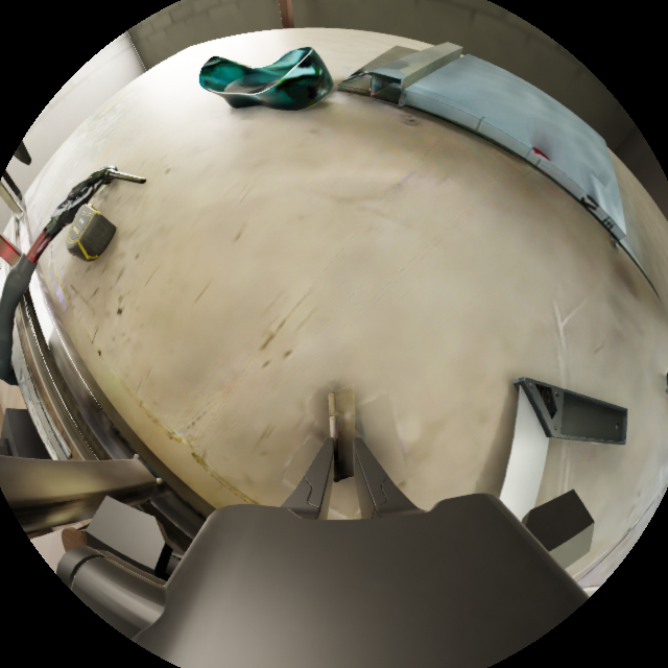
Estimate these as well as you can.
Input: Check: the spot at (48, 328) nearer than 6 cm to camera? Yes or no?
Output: no
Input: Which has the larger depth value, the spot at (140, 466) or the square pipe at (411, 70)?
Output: the square pipe at (411, 70)
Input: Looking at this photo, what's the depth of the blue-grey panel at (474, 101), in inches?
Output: 8.2 in
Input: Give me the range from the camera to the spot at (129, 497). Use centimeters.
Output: 9.0 cm
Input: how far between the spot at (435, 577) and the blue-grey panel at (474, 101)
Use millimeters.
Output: 443 mm
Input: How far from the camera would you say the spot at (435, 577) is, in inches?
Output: 0.6 in
